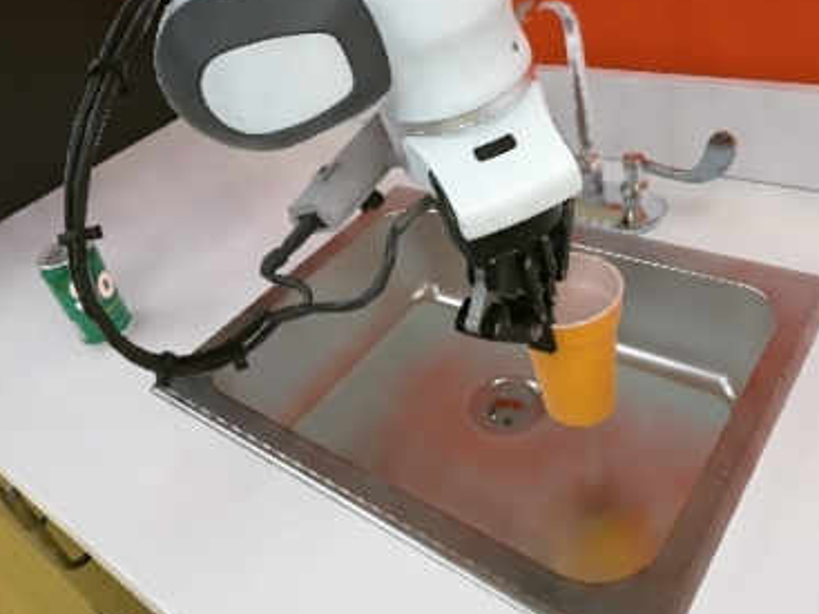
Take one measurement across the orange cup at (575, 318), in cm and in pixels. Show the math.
Actual span ~ 13.2 cm
Edge pixels: (567, 424), (580, 254)
Span in pixels = sqrt((580 - 567)**2 + (424 - 254)**2) = 170 px
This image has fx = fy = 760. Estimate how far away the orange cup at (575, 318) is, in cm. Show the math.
Distance from the camera = focal length * actual span / span in pixels = 760 * 13.2 / 170 = 59.0 cm
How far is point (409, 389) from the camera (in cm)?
77.0
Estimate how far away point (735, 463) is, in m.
0.497
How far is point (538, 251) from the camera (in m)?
0.487
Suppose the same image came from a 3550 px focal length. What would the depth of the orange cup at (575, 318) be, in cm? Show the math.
Distance from the camera = focal length * actual span / span in pixels = 3550 * 13.2 / 170 = 275.6 cm
